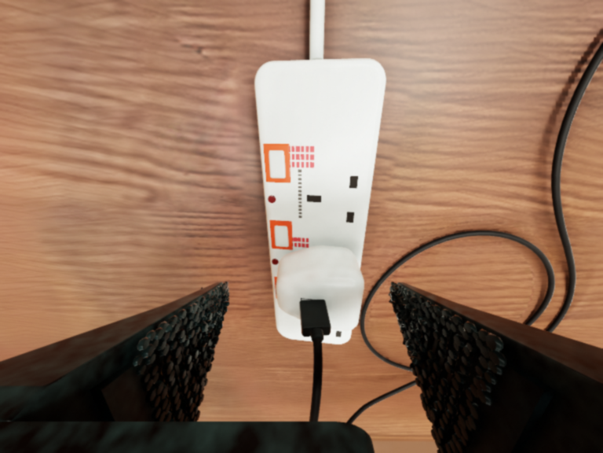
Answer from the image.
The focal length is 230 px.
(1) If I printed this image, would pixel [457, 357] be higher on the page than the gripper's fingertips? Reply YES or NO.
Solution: NO
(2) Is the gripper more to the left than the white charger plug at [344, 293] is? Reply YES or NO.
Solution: YES
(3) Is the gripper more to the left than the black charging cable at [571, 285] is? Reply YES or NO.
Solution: YES
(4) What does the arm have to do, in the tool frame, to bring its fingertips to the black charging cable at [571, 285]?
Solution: 9.2 inches to the right / 2.0 inches down / 3.1 inches forward
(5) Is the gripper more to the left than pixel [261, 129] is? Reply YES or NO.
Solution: NO
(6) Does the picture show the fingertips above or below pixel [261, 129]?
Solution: below
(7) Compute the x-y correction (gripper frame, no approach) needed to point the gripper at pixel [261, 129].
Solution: 1.0 inches to the left / 3.0 inches up
